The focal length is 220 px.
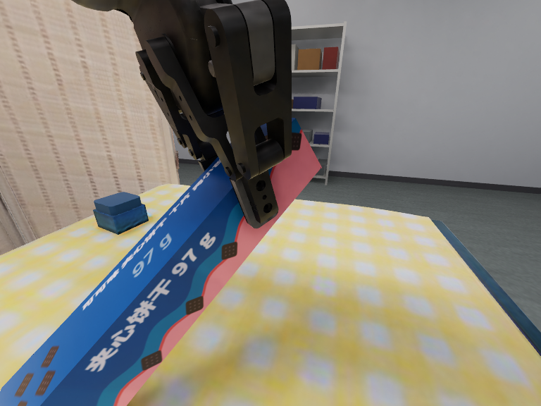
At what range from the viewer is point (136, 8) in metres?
0.10

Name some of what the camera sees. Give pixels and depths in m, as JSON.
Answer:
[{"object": "dark blue box", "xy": [130, 210], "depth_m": 0.427}]

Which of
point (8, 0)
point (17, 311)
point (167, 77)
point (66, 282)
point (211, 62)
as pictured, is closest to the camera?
point (211, 62)

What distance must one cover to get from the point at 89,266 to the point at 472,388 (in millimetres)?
474

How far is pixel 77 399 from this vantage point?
117 mm

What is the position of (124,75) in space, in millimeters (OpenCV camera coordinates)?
(-411, -360, 626)

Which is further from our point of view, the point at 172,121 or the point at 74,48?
the point at 74,48

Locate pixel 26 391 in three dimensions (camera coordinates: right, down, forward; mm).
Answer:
(-130, 100, 119)

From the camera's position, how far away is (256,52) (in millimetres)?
68

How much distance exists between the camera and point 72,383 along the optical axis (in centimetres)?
11.2

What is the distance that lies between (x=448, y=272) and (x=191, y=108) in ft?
1.34

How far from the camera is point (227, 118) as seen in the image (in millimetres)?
86

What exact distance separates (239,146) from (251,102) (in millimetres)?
19

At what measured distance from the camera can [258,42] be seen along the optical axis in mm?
67

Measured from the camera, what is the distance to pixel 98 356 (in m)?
0.12

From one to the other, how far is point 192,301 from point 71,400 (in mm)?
71

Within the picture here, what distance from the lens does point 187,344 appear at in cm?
22.7

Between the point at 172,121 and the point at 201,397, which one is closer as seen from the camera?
the point at 172,121
